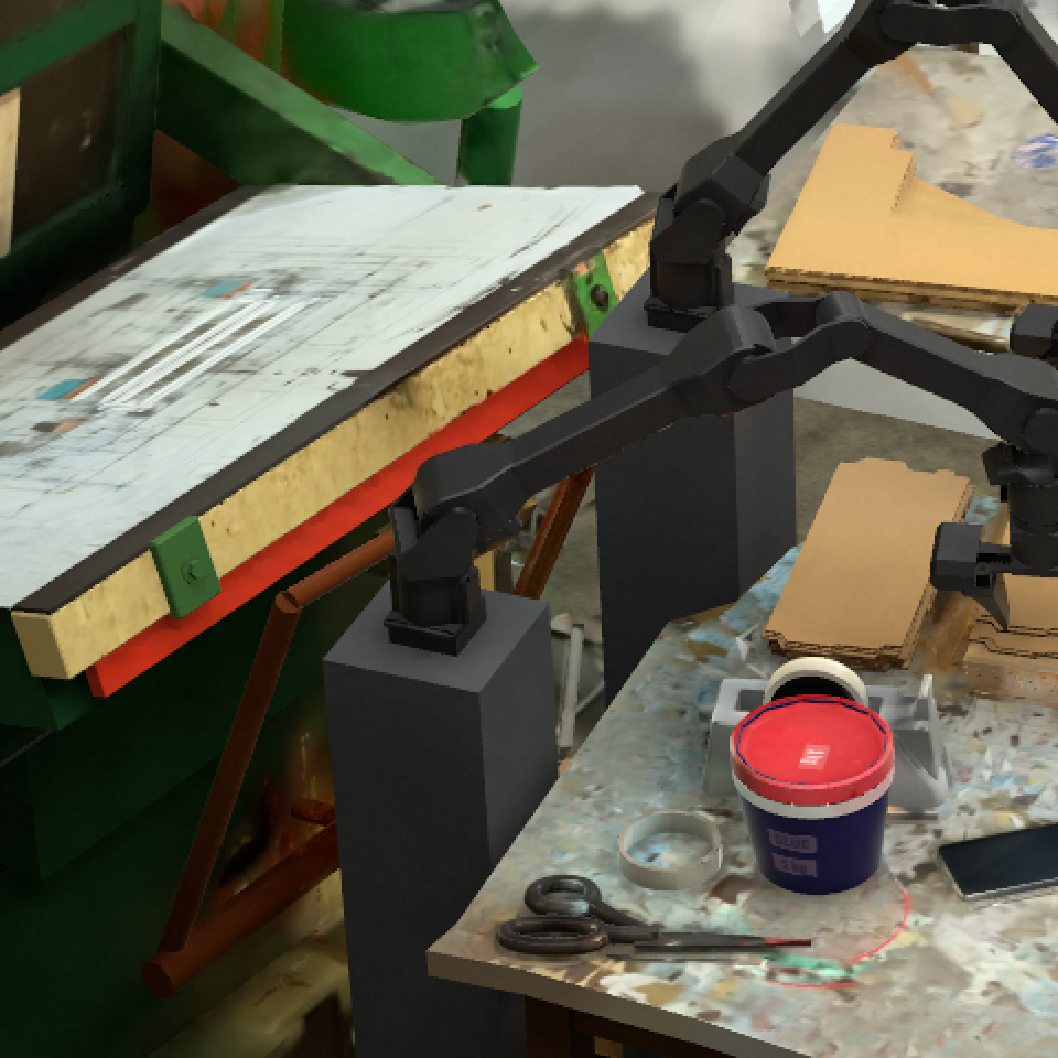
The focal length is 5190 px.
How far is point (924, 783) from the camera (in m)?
4.26
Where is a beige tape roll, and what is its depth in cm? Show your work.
Position in the image: (710, 860)
Edge pixels: (617, 849), (720, 849)
Span in pixels = 720 - 617 = 103 px
Actual span ~ 8.4 cm
Depth = focal length * actual span / span in pixels = 5190 * 8.4 / 103 = 423.3 cm
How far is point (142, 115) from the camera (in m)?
5.30
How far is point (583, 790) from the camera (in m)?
4.31
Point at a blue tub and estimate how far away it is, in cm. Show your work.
Position in the image: (836, 847)
Edge pixels: (749, 834), (885, 830)
Span in pixels = sqrt((885 - 749)**2 + (834 - 830)**2) = 136 px
Actual span ~ 10.9 cm
Depth = focal length * actual span / span in pixels = 5190 * 10.9 / 136 = 416.0 cm
